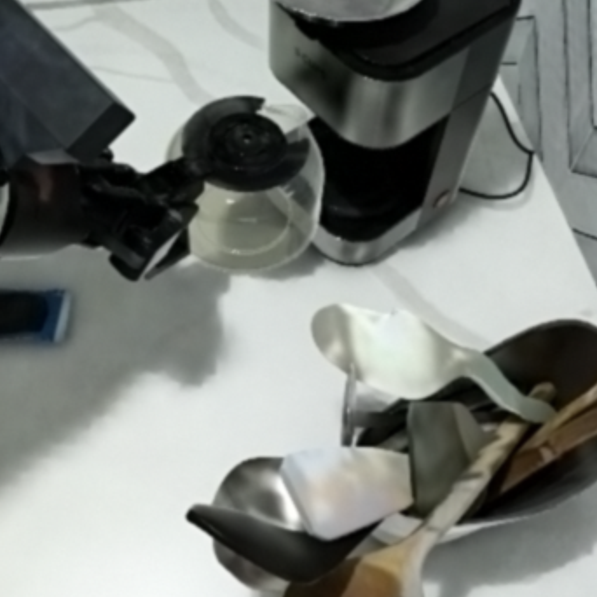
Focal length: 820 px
The distance from the camera to the black spoon near <257, 543> comes out to 39.5 cm.
As the crow flies, the glass coffee pot near <266, 145> to the surface at <243, 89> is 26.0 cm.
Looking at the surface at <423, 325> and the surface at <564, 374>, what sits nearer the lens is the surface at <423, 325>.
The pale utensil near <432, 358> is at a depth of 54.6 cm.
Between the surface at <493, 37> and the surface at <116, 351>, the one more in the foreground is the surface at <493, 37>.
